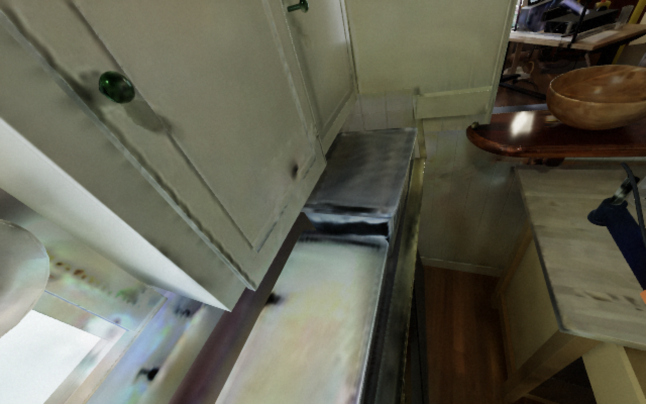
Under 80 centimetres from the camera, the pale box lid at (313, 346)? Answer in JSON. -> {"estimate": true}
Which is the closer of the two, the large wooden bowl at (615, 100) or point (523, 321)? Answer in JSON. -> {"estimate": "large wooden bowl at (615, 100)"}
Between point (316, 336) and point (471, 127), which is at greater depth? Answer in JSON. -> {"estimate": "point (471, 127)"}
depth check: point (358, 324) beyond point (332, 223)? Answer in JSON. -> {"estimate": false}
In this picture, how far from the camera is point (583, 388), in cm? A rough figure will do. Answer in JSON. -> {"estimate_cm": 81}
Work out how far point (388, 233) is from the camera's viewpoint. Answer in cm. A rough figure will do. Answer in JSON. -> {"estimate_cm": 71}
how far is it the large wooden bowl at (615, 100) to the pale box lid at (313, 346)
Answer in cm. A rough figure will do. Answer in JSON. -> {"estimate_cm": 124}
